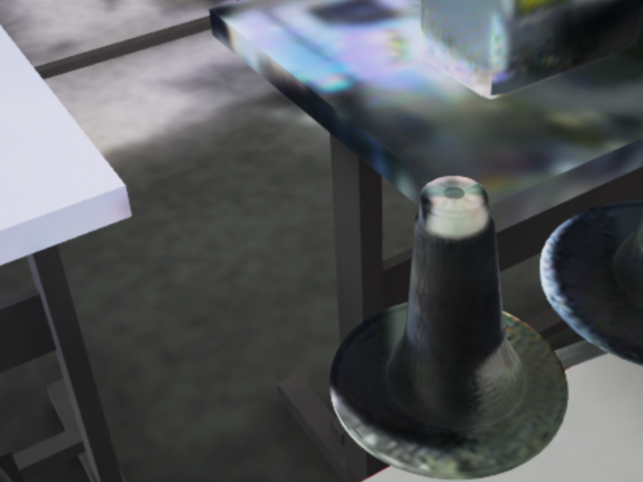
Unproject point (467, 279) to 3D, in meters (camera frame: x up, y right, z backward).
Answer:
(-0.016, 0.063, -0.403)

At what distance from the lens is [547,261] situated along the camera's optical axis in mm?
507

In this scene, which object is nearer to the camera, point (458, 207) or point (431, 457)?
point (458, 207)

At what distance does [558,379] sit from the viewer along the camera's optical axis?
46.5 centimetres

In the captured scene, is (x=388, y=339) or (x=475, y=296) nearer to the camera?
(x=475, y=296)

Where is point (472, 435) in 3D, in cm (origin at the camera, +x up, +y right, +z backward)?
(-9.1, 7.1, -44.1)

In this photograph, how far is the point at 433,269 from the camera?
1.326ft

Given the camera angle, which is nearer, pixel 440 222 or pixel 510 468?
pixel 440 222

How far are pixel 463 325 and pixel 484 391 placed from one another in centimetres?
4.0

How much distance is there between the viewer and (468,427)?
1.440 feet

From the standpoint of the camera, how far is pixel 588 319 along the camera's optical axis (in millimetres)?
471

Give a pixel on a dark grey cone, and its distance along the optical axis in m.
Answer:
(470, 390), 0.434 m

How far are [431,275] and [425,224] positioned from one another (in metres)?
0.024

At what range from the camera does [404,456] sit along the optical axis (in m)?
0.434

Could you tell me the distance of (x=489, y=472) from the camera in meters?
0.423

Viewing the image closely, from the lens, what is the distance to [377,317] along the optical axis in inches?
19.83

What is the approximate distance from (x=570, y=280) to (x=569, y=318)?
3.1 cm

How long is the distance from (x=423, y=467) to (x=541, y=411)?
0.067 meters
